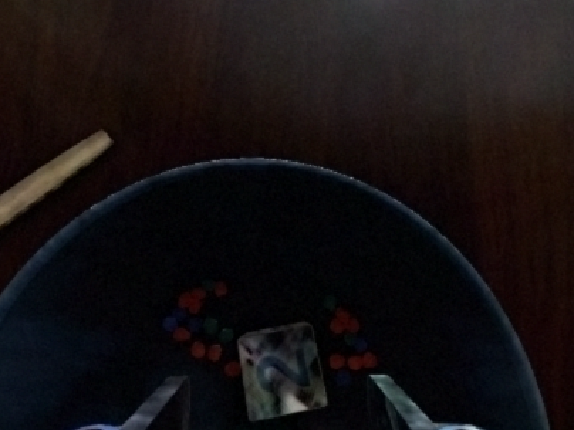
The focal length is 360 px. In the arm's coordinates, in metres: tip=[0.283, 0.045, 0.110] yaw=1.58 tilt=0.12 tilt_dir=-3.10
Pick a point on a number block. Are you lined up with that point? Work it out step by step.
Number block: at (269, 364)
Spot straight below the gripper: (280, 387)
Error right in the image ≈ -0.004 m
Error up in the image ≈ 0.009 m
Image right, in the arm's axes = (cos(yaw), sin(yaw)) = (cos(1.58), sin(1.58)) = (-0.009, 1.000)
Image up, in the arm's axes = (-sin(yaw), cos(yaw)) = (-1.000, -0.009)
Move = error right × image right + error up × image up = -0.004 × (-0.009, 1.000) + 0.009 × (-1.000, -0.009) = (-0.009, -0.004) m
Goal = tip + move = (0.283, 0.045) + (-0.009, -0.004) = (0.274, 0.041) m
Distance to move = √((-0.009)² + (-0.004)²) = 0.010 m
Lined up (within 0.02 m)? 0.010 < 0.02, so yes
